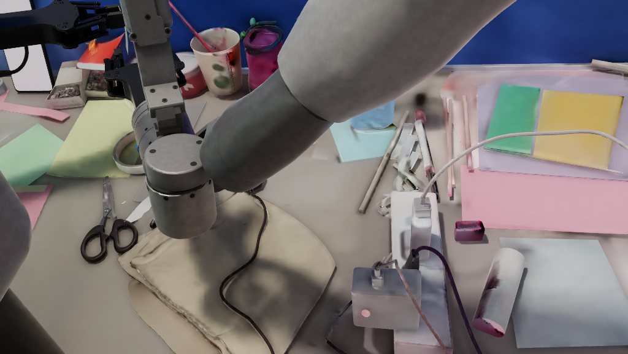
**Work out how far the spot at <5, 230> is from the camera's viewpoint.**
0.320 meters

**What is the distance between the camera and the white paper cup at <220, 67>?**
0.813 meters

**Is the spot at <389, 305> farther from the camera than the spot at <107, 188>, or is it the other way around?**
the spot at <107, 188>

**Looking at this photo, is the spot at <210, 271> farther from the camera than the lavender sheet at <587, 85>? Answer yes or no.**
no

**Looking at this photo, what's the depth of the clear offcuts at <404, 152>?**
0.714 meters

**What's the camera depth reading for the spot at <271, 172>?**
0.435 meters

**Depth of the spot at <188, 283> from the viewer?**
0.596 meters

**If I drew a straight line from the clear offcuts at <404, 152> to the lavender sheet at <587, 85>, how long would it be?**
0.303 meters

